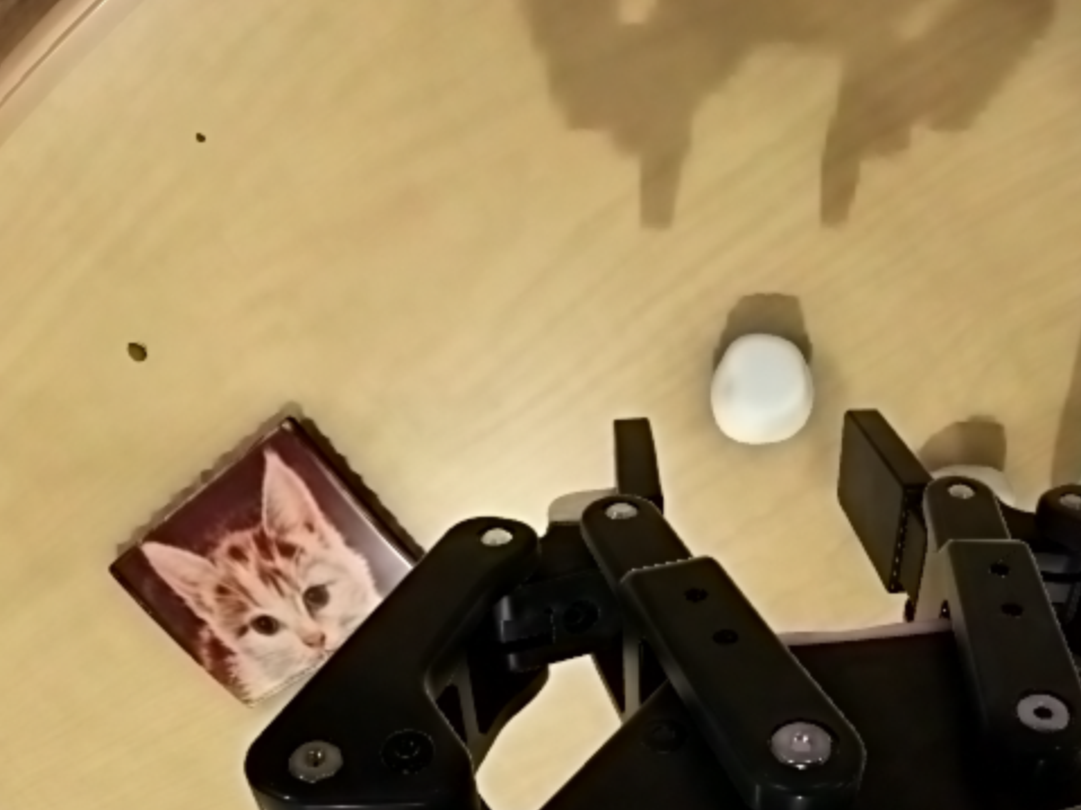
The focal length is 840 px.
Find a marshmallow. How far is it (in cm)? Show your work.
Location: (777, 382)
Opposite edges: (761, 334), (761, 442)
Apparent span = 442 - 334 = 108 px
Actual span ≈ 2.9 cm
Distance from the camera = focal length · actual span / apparent span = 840 · 2.9 / 108 = 22.6 cm
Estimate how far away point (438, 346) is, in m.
0.23
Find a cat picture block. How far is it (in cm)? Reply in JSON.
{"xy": [287, 513], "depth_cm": 24.5}
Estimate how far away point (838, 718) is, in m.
0.07
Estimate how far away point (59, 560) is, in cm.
26.2
